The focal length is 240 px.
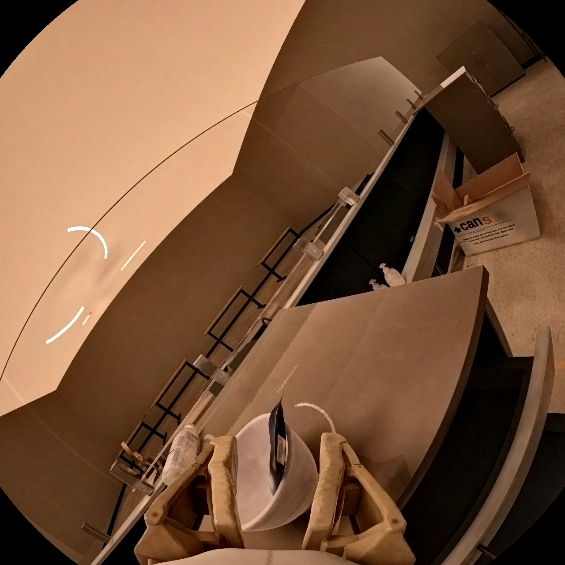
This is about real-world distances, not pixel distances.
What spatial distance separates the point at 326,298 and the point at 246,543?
79.3 centimetres

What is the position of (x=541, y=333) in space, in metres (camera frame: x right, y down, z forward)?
(0.310, 0.061, 0.161)

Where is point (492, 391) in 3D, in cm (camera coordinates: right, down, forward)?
(34.4, 17.8, 25.6)

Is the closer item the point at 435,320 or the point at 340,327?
the point at 435,320

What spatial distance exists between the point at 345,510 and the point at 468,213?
4.528 ft

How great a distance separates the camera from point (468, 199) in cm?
115.7

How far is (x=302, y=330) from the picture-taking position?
49.9cm

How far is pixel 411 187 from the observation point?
1.230 m

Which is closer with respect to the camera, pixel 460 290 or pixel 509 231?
pixel 460 290

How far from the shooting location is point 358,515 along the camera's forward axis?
71mm

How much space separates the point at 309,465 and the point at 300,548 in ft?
0.309

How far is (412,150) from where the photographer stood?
1.348m

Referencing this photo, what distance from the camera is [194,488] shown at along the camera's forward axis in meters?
0.076

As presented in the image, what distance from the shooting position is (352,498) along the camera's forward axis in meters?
0.075

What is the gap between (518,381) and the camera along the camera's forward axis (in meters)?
0.197

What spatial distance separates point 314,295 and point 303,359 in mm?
477

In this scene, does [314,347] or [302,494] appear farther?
[314,347]
